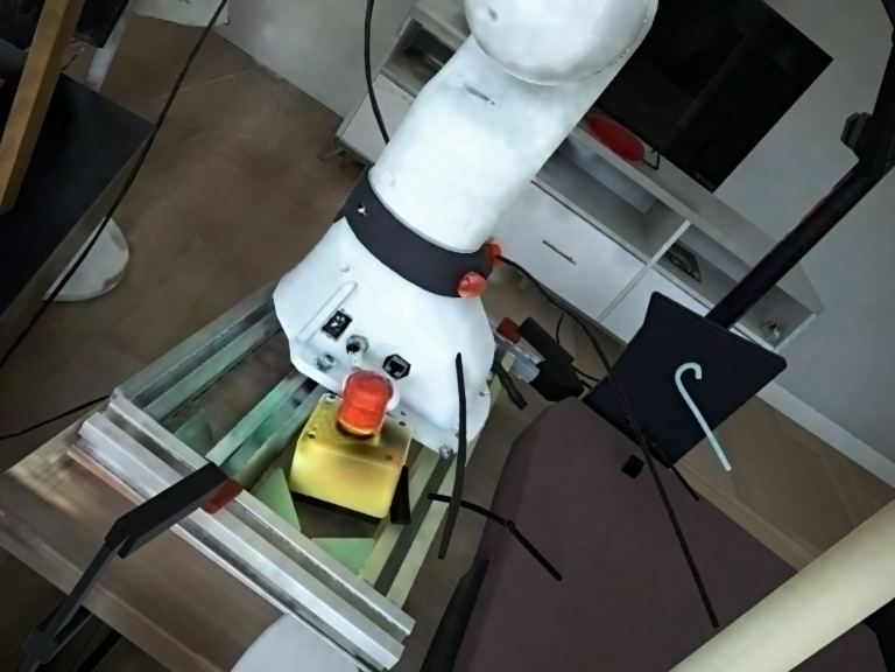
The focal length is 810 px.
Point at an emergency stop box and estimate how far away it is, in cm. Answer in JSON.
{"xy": [335, 441], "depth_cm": 58.8}
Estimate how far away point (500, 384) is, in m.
0.864
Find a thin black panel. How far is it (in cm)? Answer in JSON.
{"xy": [692, 397], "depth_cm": 87.1}
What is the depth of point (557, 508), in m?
0.693
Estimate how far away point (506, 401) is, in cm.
89.4
